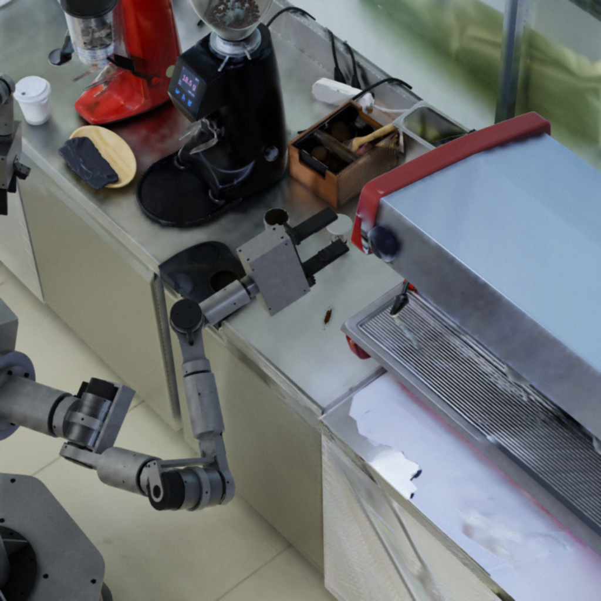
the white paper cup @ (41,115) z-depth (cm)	378
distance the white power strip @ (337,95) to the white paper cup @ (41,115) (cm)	70
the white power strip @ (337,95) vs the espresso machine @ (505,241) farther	white power strip
